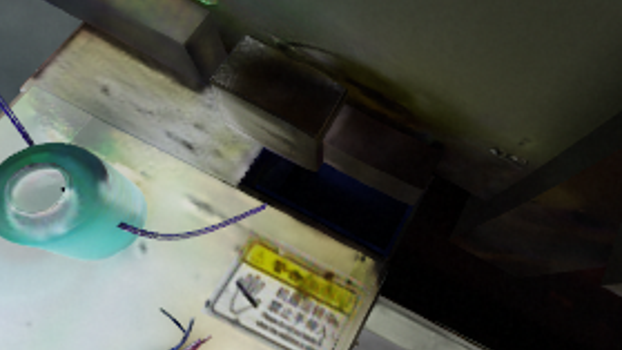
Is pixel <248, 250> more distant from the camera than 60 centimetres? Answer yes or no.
no
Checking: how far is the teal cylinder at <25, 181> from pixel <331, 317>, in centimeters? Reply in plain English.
Somewhere around 17.7 centimetres.
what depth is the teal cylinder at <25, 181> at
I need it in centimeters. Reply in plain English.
I'd say 29.1 centimetres.
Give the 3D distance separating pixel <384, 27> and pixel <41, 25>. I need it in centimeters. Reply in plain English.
It comes to 134.7 centimetres.
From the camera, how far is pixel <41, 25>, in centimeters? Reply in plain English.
Depth: 137.4 centimetres.
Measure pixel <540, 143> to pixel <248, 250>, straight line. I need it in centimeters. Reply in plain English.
Somewhere around 19.7 centimetres.
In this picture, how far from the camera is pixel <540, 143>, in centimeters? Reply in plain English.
Somewhere near 22.8 centimetres.
